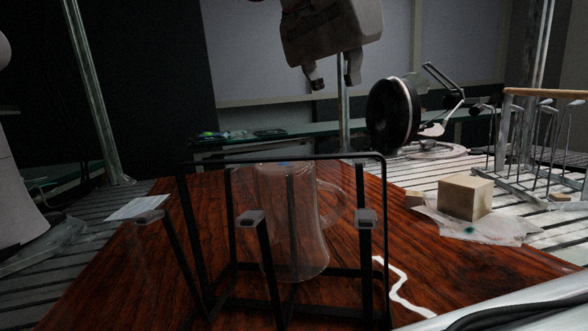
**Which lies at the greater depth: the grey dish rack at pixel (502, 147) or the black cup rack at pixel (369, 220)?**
The grey dish rack.

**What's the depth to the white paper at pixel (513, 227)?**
14.8in.

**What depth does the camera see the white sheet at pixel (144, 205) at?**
24.4in.

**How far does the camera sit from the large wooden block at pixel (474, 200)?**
16.0in.

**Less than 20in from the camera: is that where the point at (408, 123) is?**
No.

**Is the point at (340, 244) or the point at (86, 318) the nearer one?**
The point at (86, 318).

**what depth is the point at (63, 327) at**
11.0in.

